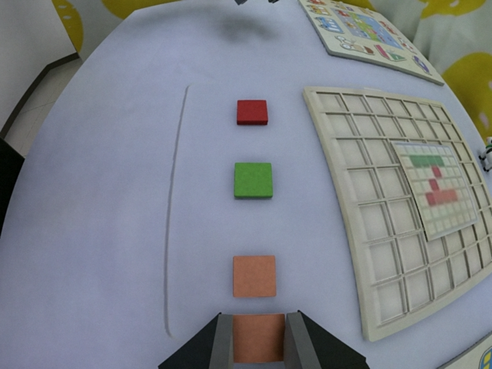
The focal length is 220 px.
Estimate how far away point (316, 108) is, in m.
0.178
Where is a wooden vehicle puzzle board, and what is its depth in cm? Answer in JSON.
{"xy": [362, 31], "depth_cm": 27.6}
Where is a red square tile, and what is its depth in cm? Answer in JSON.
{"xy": [253, 111], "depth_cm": 17.7}
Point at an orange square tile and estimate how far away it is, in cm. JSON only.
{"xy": [252, 268], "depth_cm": 12.5}
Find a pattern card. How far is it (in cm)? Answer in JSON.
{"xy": [431, 190], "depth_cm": 14.0}
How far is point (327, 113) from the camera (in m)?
0.177
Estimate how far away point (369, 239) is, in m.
0.129
